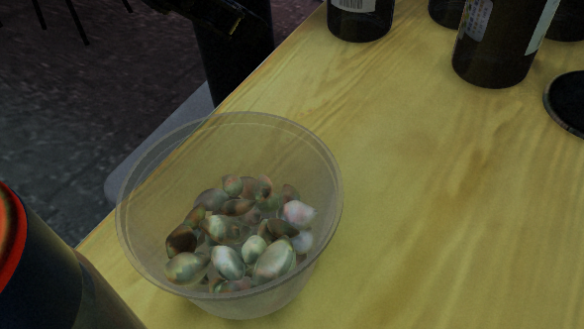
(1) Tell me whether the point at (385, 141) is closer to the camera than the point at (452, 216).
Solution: no
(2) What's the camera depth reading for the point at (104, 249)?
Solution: It's 34.3 cm away.
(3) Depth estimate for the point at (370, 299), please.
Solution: About 30.6 cm.
